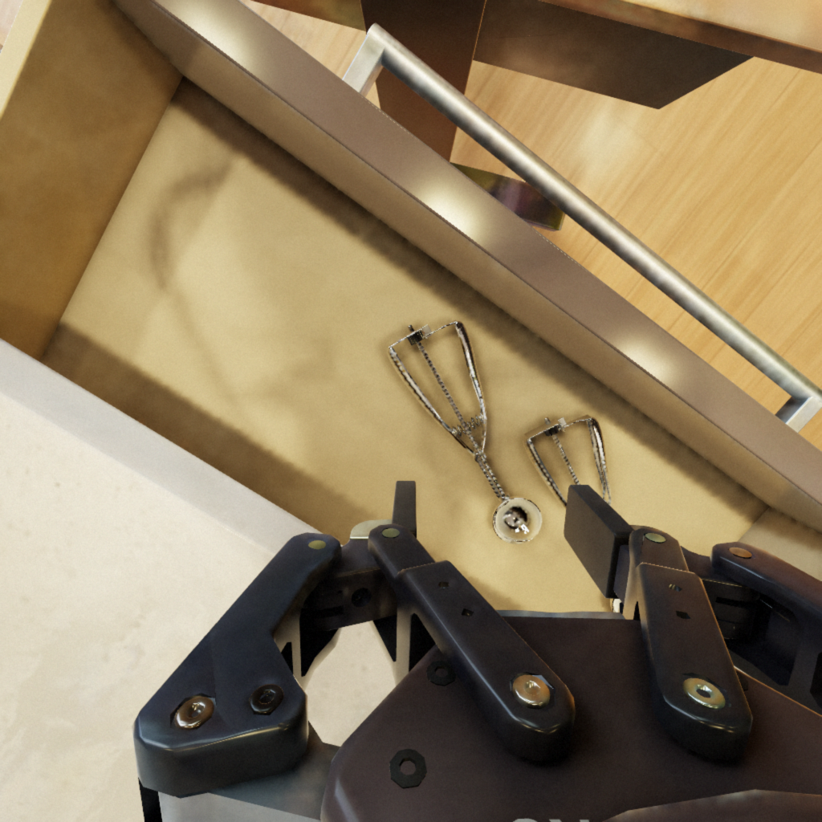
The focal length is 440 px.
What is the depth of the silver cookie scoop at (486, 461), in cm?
38.3
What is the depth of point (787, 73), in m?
0.946
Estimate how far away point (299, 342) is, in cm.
36.3
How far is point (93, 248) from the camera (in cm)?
34.2
